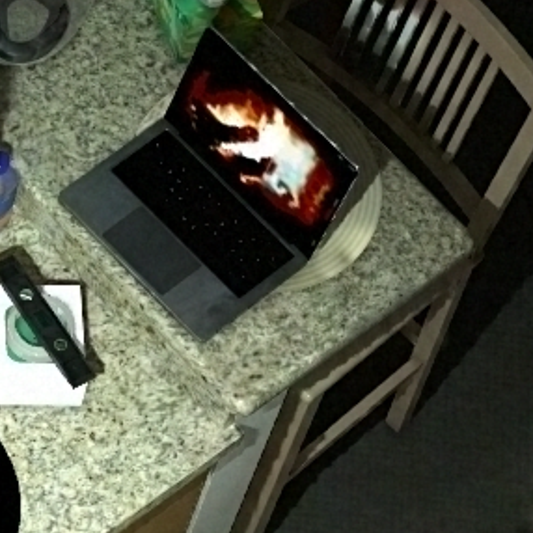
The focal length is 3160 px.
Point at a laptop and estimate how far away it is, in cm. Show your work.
Position in the image: (232, 157)
Edges: (131, 275), (294, 106)
Size in pixels = sqrt((294 - 131)^2 + (275 - 106)^2) = 235 px
Real size ≈ 33.9 cm
Distance = focal length * real size / size in pixels = 3160 * 33.9 / 235 = 455.8 cm
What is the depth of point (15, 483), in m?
2.706
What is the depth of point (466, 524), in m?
5.520
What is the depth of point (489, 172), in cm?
587.6
